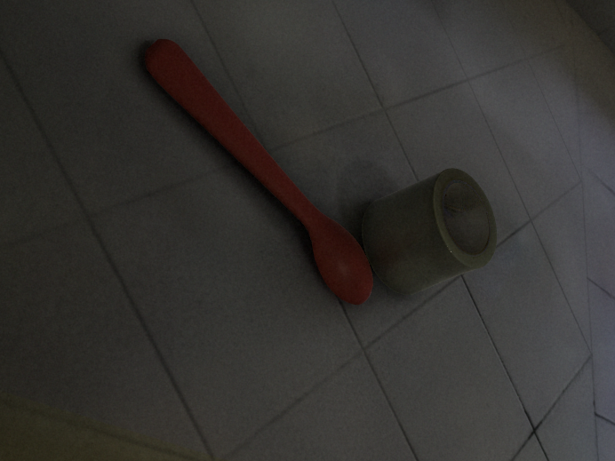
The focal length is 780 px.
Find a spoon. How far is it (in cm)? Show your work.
Pixel: (325, 234)
Edges: (155, 40), (369, 296)
Size in pixels = sqrt((369 - 155)^2 + (296 - 40)^2) = 334 px
Actual size ≈ 15.5 cm
Depth = focal length * actual size / size in pixels = 780 * 15.5 / 334 = 36.2 cm
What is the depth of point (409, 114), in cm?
47.9
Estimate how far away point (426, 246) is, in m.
0.389
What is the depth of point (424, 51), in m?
0.512
